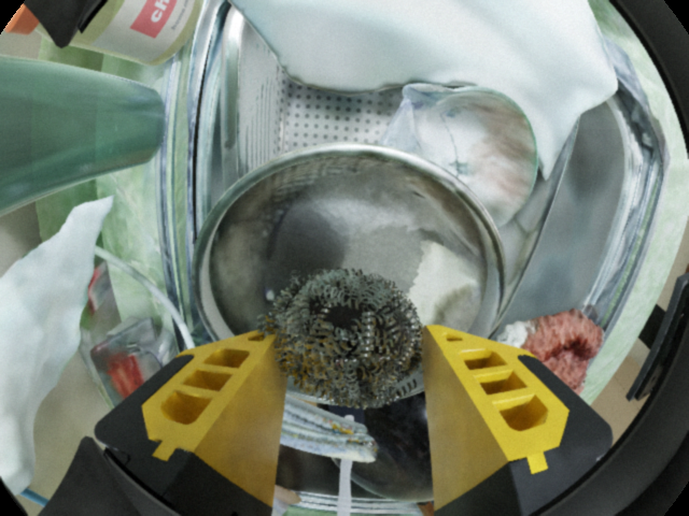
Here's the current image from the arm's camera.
The gap between the jaw tips and the thin hose at (x=168, y=302) is about 145 mm.
